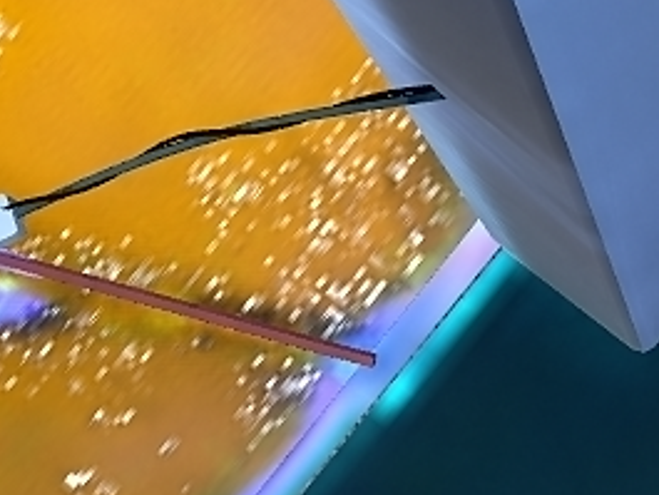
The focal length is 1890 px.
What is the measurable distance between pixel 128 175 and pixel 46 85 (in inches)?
1.06

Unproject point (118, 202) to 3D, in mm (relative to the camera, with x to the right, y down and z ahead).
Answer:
(-43, -9, 390)

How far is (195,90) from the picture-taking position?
39.1cm

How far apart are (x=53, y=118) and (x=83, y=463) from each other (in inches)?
2.84

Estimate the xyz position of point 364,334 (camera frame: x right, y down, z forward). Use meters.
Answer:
(0.007, 0.017, 0.374)

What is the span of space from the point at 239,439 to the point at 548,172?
0.16 m

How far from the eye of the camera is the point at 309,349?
1.221 ft

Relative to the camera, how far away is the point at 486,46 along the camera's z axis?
0.18m

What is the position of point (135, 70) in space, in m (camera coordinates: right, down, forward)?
(-0.040, -0.037, 0.395)

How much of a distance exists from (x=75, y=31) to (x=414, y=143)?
77mm

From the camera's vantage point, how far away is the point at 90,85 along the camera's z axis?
0.40 metres

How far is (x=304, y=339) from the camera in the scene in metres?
0.37

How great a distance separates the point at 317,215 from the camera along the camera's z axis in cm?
38.1

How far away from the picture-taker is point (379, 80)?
15.10 inches

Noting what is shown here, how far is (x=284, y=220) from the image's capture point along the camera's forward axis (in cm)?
38.2

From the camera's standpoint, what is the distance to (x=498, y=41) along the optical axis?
17.1 cm
